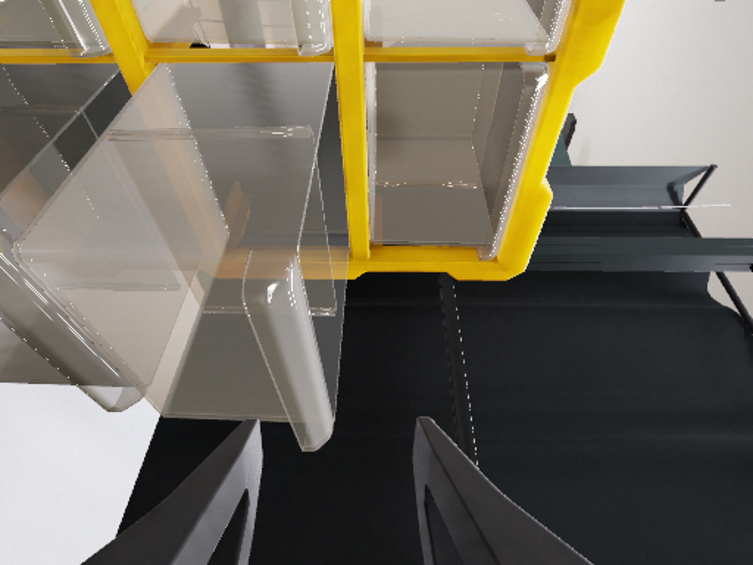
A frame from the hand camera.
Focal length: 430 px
point (11, 427) depth (from camera) (metres) = 0.259
point (519, 264) along-axis offset from the gripper tips (metres) = 0.162
axial distance tip to point (108, 417) (metres) = 0.203
point (108, 417) left-right relation to gripper = left
left/right shift for point (11, 427) (metres; positive means right) = -0.203
